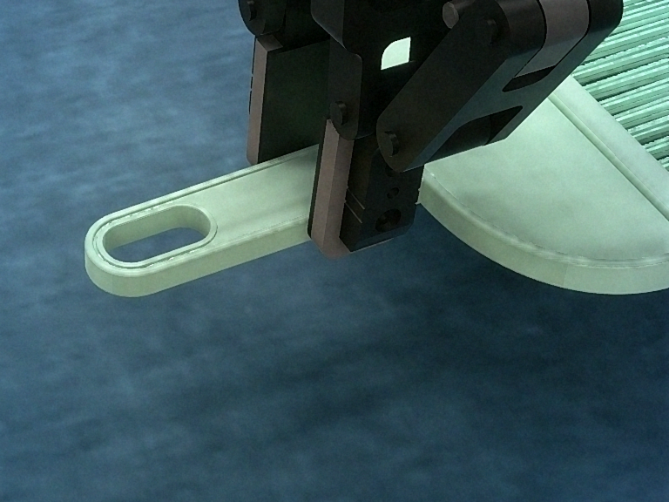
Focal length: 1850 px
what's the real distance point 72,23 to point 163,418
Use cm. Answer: 15.5 cm
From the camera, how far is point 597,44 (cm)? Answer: 32.9 cm
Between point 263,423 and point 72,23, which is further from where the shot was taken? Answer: Point 72,23
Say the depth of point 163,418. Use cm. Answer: 42.6 cm
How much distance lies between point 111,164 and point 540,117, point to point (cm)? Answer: 12.2 cm
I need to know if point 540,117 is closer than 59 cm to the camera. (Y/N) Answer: Y
